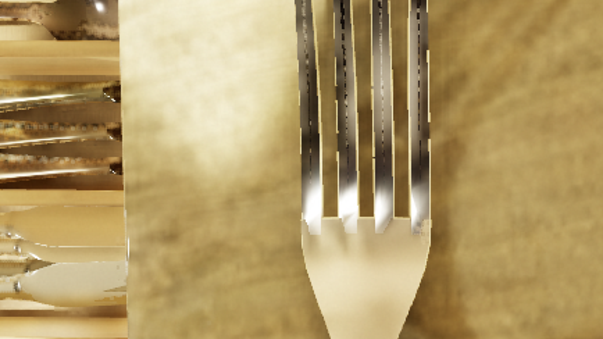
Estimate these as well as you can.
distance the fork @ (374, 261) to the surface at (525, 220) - 3.0 centimetres
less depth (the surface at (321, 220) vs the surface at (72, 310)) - the surface at (321, 220)
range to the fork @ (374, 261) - 8.7 centimetres
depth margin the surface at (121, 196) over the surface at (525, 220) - 12.4 centimetres
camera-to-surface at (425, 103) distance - 8.1 centimetres
